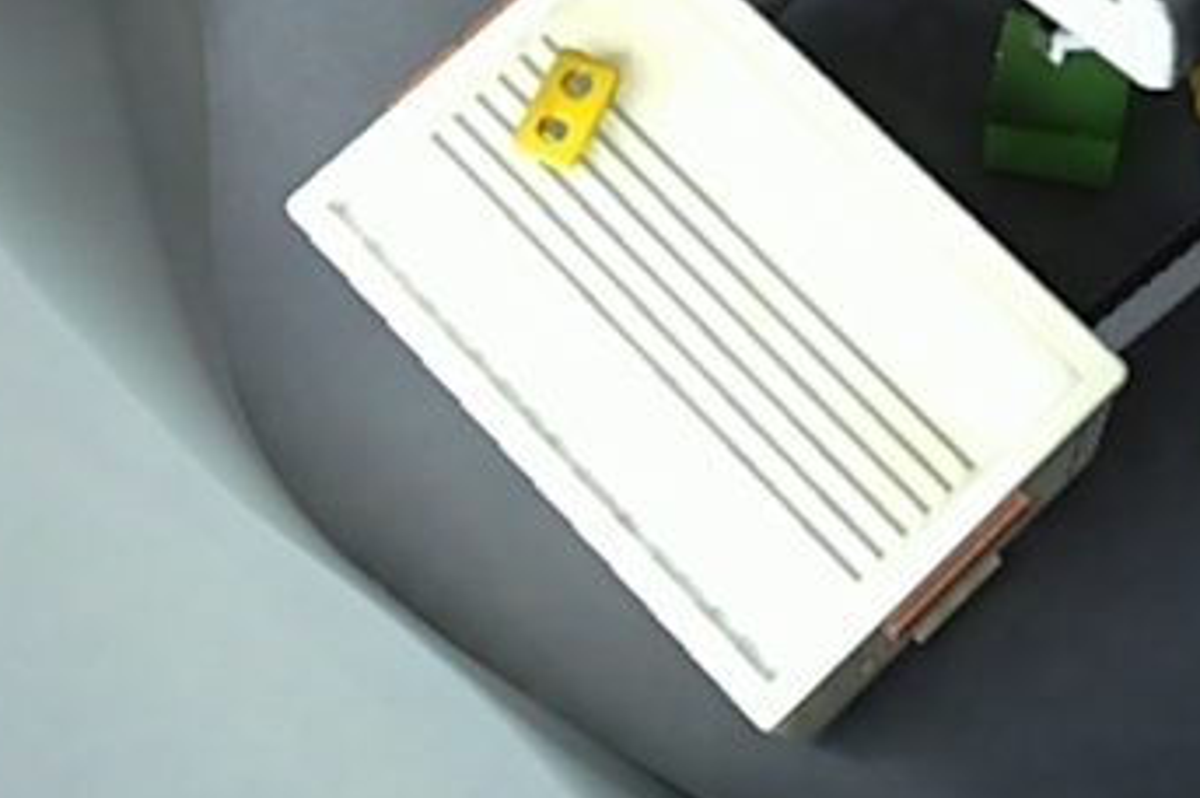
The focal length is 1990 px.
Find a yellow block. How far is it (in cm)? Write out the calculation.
Pixel: (568, 61)
Endpoints: (539, 160), (594, 57)
Size in pixels = √((594 − 539)² + (160 − 57)²) = 117 px
Physical size ≈ 4.6 cm
Distance from the camera = focal length × physical size ÷ size in pixels = 1990 × 4.6 ÷ 117 = 78.2 cm
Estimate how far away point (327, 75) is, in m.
0.96
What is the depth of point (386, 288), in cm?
74.8
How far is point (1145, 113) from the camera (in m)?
0.93
